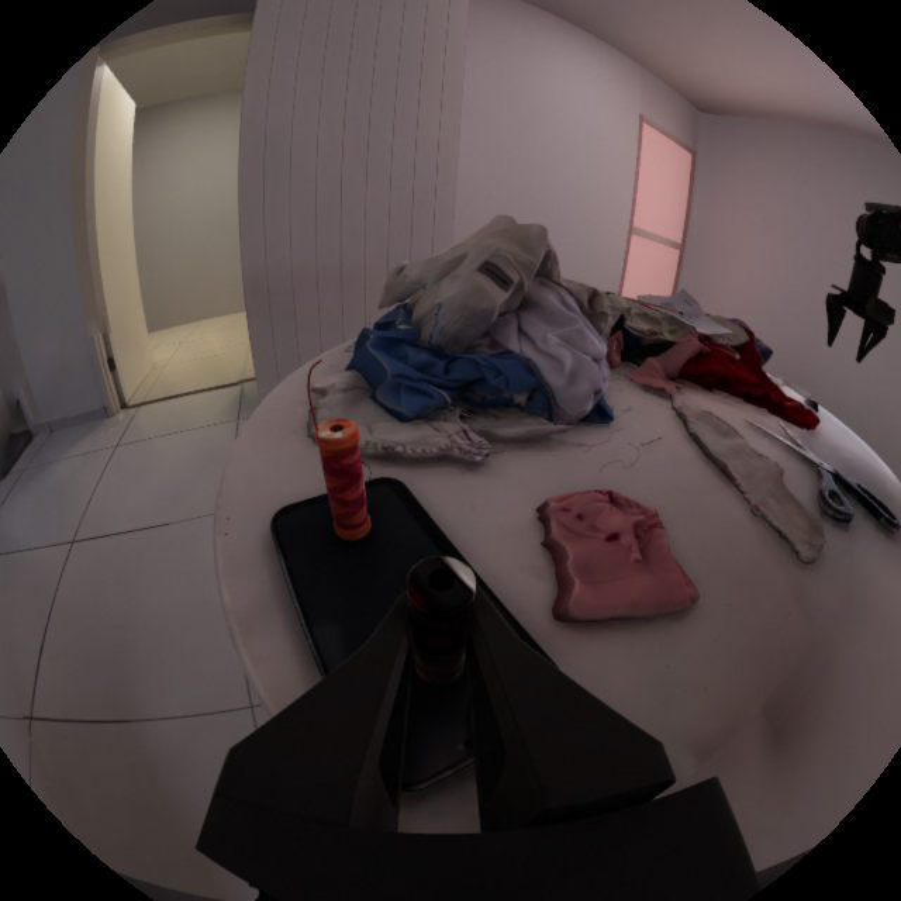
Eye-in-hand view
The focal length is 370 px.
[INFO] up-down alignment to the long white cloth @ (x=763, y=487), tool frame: 1.4 inches down
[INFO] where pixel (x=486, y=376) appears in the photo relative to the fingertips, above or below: above
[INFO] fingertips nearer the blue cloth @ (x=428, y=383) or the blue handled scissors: the blue cloth
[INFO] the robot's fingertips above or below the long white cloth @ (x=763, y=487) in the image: below
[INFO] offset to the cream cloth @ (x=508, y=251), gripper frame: 2.5 inches right, 5.7 inches up, 11.0 inches forward
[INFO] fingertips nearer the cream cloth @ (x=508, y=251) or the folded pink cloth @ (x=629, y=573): the folded pink cloth
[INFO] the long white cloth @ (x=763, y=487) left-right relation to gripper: right
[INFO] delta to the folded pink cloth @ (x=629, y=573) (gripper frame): 3.7 inches right, 1.3 inches down, 1.8 inches forward
